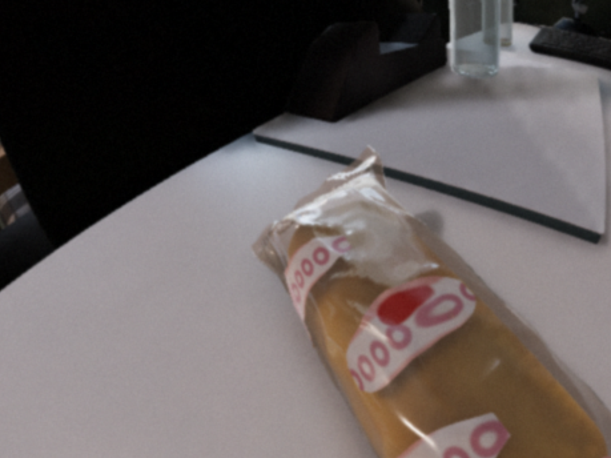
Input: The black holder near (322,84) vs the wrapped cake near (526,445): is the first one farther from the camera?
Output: yes
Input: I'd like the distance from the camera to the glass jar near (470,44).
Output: 22.8 centimetres
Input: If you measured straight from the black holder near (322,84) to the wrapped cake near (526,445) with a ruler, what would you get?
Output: 21.0 centimetres
